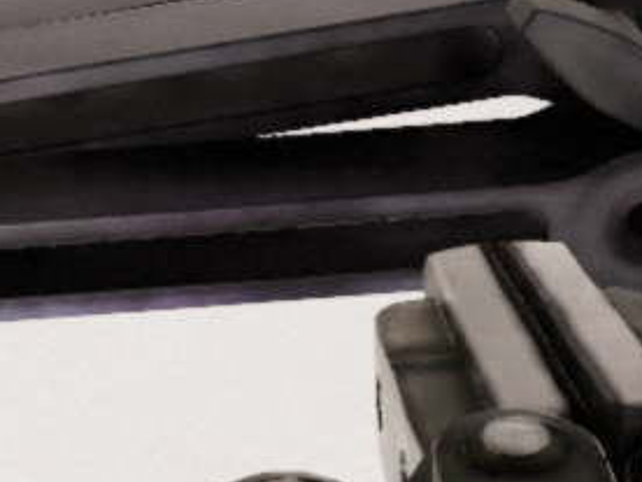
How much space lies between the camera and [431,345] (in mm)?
153

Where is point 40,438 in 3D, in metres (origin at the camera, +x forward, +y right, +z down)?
(0.556, -0.094, 0.067)

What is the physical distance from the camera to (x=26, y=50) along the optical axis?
0.27m

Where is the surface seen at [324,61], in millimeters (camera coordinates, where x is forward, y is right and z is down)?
(288, 1, -31)

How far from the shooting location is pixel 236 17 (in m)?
0.28

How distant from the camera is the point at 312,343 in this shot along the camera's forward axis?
1.812 ft

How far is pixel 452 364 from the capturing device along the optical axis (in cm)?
15.0

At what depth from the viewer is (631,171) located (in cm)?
25.7

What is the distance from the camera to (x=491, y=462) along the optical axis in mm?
124

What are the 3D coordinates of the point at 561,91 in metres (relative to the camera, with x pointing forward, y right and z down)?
(0.278, 0.039, -0.025)

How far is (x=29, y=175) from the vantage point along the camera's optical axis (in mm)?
261

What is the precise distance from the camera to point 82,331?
1.768 feet

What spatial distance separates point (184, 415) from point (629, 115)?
0.33m
